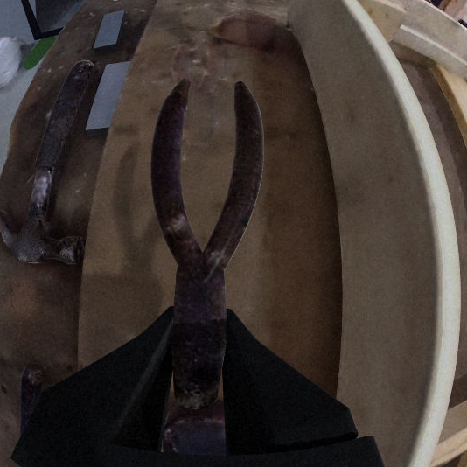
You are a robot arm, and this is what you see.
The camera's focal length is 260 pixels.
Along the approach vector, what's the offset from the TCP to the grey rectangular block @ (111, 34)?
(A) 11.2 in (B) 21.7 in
(A) 11.2 in
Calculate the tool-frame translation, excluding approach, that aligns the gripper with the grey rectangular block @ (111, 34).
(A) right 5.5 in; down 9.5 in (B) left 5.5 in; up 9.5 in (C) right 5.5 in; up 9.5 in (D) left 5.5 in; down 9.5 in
(B) left 5.5 in; up 9.5 in
